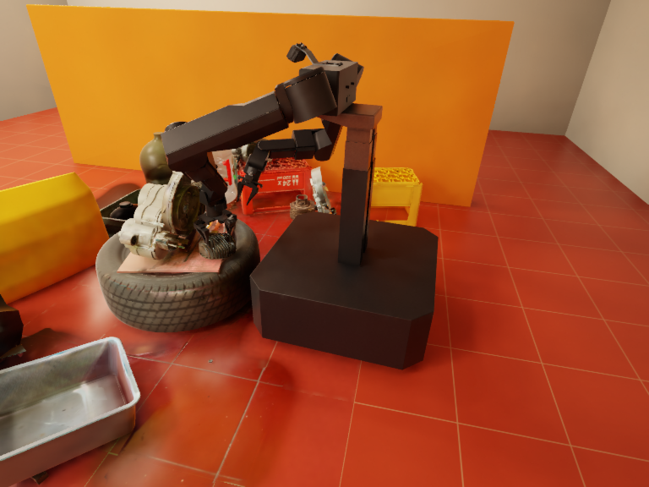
The picture puts the grey tray at (33,426) at a depth of 105.3 centimetres.
The estimated depth of the surface at (501,475) from the camera is 100.1 centimetres.
As far as I can tell, the surface at (569,397) is 121.4 centimetres from the camera.
Looking through the camera, the surface at (125,390) is about 114.7 centimetres away.
In camera coordinates, the surface at (427,372) has a depth of 128.4 centimetres.
Given the surface at (440,326) and the surface at (13,444), the farther one from the lens is the surface at (440,326).
